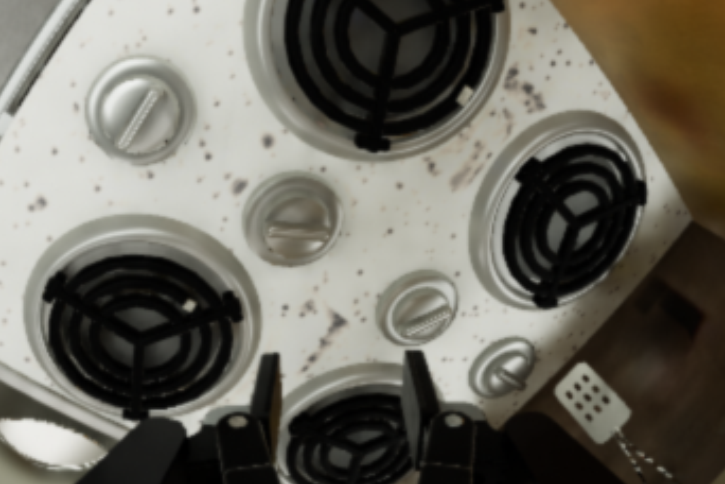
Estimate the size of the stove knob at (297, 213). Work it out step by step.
Physical size ≈ 5.2 cm
Edge pixels: (256, 255), (329, 182)
Size in pixels = √((329 - 256)² + (255 - 182)²) = 103 px
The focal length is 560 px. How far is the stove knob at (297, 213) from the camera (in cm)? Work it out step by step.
Distance from the camera = focal length · physical size / size in pixels = 560 · 5.2 / 103 = 28.3 cm
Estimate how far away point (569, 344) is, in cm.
37.6
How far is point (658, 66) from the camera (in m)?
0.23
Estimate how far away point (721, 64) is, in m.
0.18
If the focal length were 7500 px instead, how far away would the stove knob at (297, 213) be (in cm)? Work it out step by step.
Distance from the camera = focal length · physical size / size in pixels = 7500 · 5.2 / 103 = 378.6 cm
